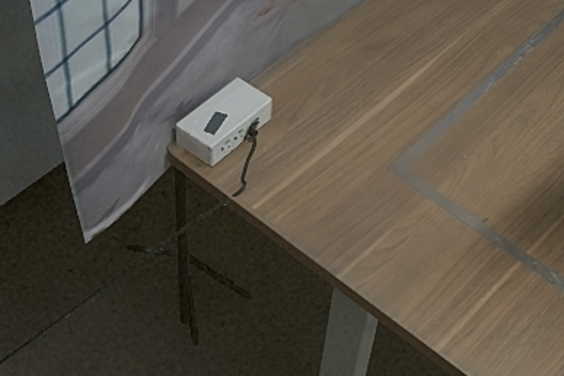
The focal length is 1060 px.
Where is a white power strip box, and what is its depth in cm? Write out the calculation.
Location: (216, 120)
Endpoints: (187, 151), (260, 91)
Apparent span = sqrt((260 - 187)**2 + (151 - 91)**2) = 94 px
Physical span ~ 14.6 cm
Depth = focal length * physical span / apparent span = 1060 * 14.6 / 94 = 164.6 cm
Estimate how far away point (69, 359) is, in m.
2.346
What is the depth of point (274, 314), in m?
2.482
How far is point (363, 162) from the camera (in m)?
1.630
